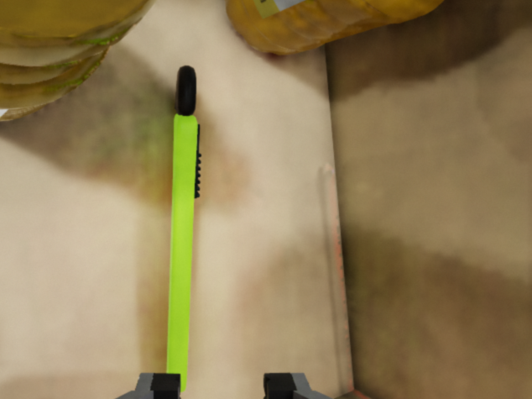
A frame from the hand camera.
Operator: In your own frame, how far and which ways do you need to move to touch the green box cutter?
Robot: Left 1.6 centimetres; up 6.8 centimetres; forward 3.8 centimetres.
Operator: How far does pixel (x=469, y=195) sit from the gripper fingertips?
Robot: 13.1 centimetres.
